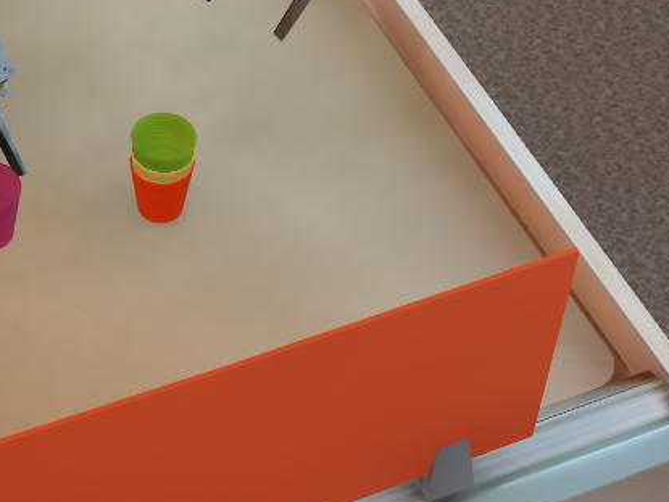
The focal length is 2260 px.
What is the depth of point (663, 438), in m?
2.404
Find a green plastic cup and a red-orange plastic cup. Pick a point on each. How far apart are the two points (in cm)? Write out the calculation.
Green plastic cup: pixel (176, 146), depth: about 263.8 cm
Red-orange plastic cup: pixel (160, 210), depth: about 263.8 cm
Difference across the image: about 7.8 cm
Depth difference = 263.8 - 263.8 = 0.0 cm
Distance = sqrt(difference across the image^2 + depth difference^2) = sqrt(7.8^2 + 0.0^2) = 7.8 cm
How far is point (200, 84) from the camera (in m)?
2.817
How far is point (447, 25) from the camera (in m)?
3.953
